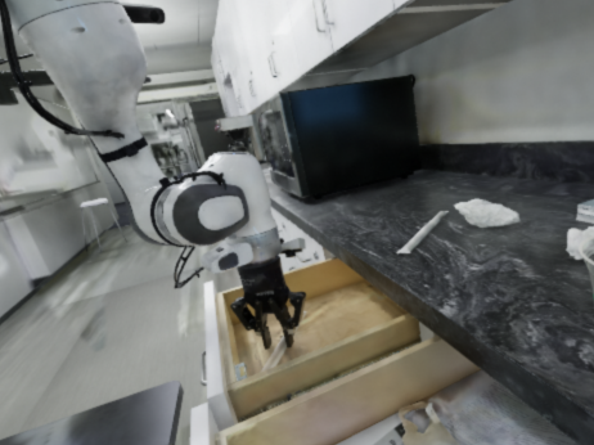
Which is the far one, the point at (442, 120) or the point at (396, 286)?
the point at (442, 120)
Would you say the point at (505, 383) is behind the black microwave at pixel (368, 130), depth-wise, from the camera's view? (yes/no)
no
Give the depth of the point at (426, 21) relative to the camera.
roughly 0.944 m
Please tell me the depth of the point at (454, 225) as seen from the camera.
roughly 0.664 m
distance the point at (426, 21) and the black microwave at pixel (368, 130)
roughly 0.351 m
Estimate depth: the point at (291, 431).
roughly 0.418 m
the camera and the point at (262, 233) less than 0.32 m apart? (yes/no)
no
